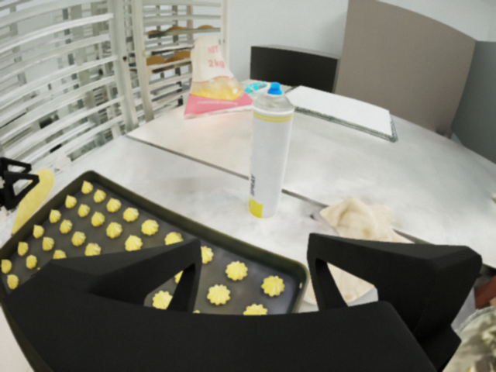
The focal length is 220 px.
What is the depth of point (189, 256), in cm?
8.4
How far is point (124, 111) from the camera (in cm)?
73.1
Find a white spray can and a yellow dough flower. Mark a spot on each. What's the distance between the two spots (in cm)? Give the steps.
White spray can: pixel (271, 165), depth ≈ 35.8 cm
Yellow dough flower: pixel (232, 270), depth ≈ 32.8 cm
Difference across the image ≈ 17.8 cm
Depth difference = 35.8 - 32.8 = 3.0 cm
Straight-line distance = √(difference across the image² + depth difference²) = √(17.8² + 3.0²) = 18.1 cm
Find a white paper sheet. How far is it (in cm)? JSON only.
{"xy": [354, 110], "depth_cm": 94.8}
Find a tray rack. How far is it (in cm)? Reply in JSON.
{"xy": [136, 11], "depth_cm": 56.8}
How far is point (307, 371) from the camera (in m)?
0.018
